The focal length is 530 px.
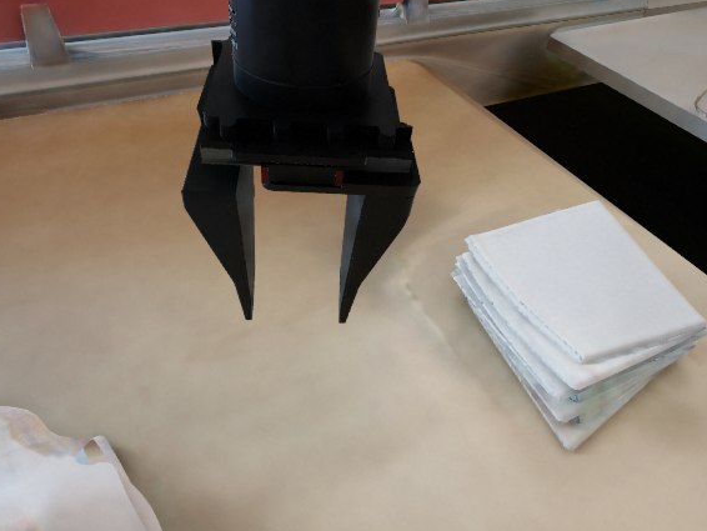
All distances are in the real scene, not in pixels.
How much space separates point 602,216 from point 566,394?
0.197 m

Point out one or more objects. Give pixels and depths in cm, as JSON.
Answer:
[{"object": "folded towel", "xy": [625, 317], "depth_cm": 43.6}]

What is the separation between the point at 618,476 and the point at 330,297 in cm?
29.0

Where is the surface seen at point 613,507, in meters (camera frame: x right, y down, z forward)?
(0.195, 0.182, 0.395)

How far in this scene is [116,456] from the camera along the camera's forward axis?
386 millimetres

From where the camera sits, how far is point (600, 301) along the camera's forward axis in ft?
1.466

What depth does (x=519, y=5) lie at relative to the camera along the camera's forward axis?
107.7 centimetres

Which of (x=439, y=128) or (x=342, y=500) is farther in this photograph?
(x=439, y=128)

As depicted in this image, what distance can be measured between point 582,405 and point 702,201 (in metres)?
0.694

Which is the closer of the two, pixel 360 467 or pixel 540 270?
pixel 360 467

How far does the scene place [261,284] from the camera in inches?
21.04

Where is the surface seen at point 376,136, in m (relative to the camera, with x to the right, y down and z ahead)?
(0.009, -0.050, 0.206)

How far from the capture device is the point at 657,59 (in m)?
1.036

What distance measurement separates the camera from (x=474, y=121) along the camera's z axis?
0.819 m

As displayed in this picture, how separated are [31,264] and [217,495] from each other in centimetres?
31.9

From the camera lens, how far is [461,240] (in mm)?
609

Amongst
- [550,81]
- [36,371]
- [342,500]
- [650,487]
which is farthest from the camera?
[550,81]

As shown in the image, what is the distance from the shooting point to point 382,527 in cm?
37.1
